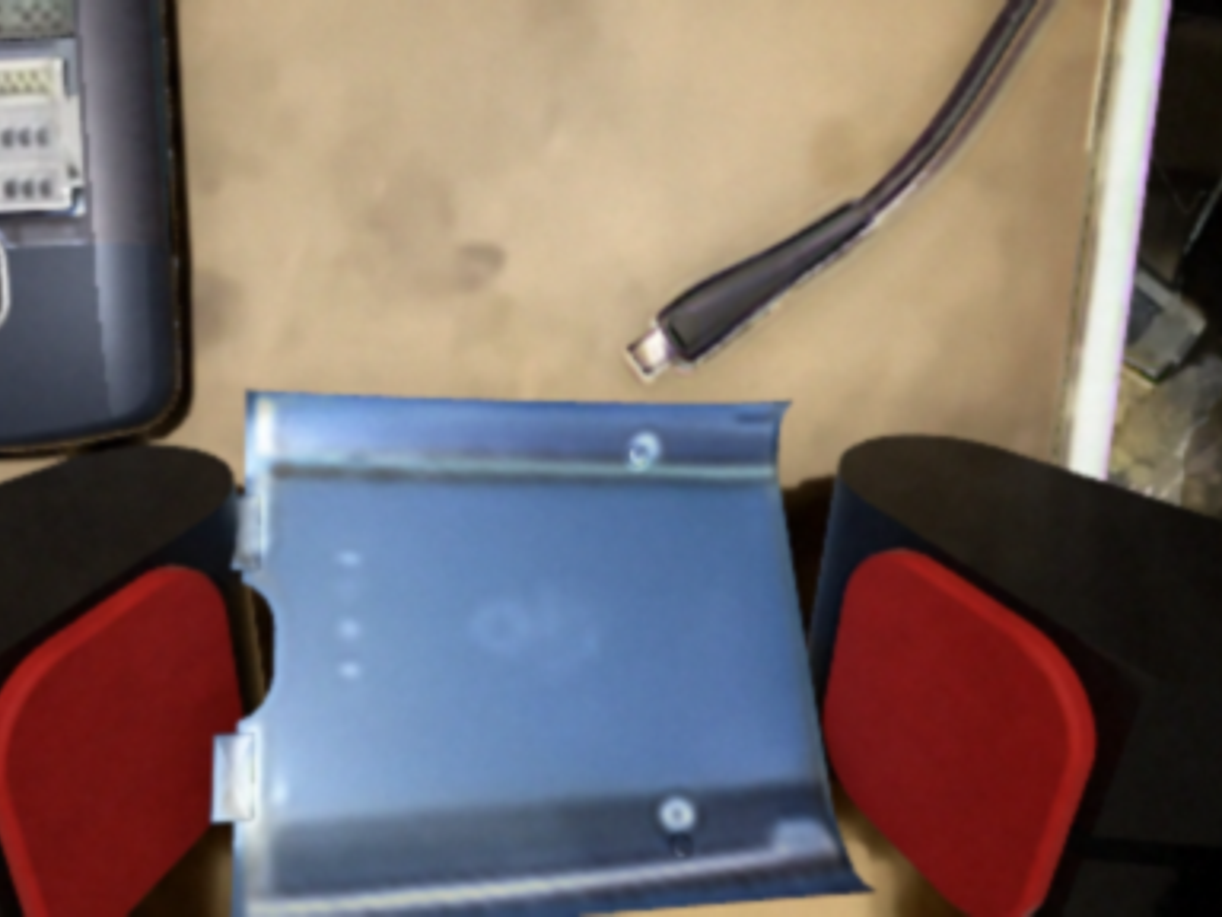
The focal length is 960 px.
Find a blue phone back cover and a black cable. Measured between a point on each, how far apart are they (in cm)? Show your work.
Blue phone back cover: at (552, 743), depth ≈ 11.1 cm
Black cable: at (685, 339), depth ≈ 14.6 cm
Difference in the image plane ≈ 5.6 cm
Depth difference = 14.6 − 11.1 = 3.5 cm
Distance = √(difference in the image plane² + depth difference²) = √(5.6² + 3.5²) = 6.6 cm
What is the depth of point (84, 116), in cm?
13.9
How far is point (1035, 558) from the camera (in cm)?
9.4
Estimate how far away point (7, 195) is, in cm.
14.4
